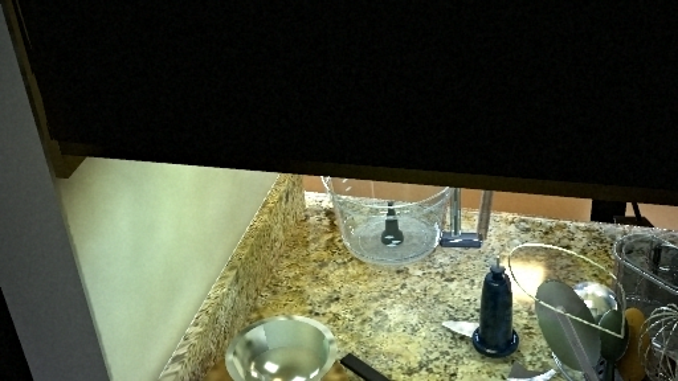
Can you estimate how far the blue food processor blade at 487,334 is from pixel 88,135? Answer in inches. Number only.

25.5

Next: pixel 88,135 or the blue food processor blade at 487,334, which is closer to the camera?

pixel 88,135

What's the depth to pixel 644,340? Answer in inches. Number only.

40.3

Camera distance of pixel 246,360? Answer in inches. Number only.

46.0

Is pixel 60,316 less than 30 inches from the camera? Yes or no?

no

